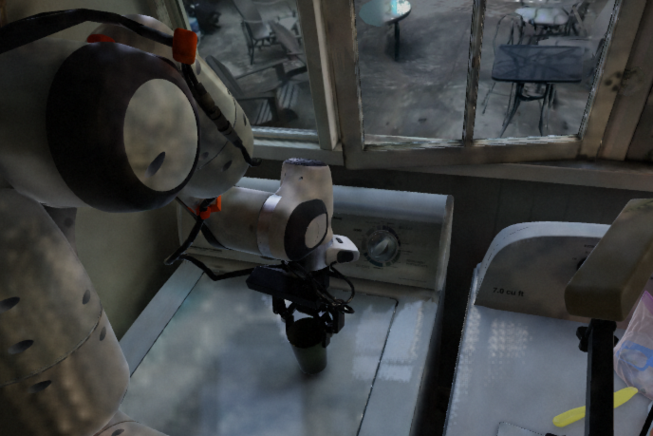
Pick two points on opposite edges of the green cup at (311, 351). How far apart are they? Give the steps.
Real span ≈ 11.3 cm
Endpoints: (298, 320), (320, 371)
Span in the image = √((320 - 298)² + (371 - 320)²) = 56 px
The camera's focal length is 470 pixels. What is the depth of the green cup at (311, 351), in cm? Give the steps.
Depth = focal length · real span / span in the image = 470 · 11.3 / 56 = 94.8 cm
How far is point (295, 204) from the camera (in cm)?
66.0
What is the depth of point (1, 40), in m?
0.24
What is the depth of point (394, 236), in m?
1.04
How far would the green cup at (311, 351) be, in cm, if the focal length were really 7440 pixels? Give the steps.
Depth = focal length · real span / span in the image = 7440 · 11.3 / 56 = 1501.3 cm
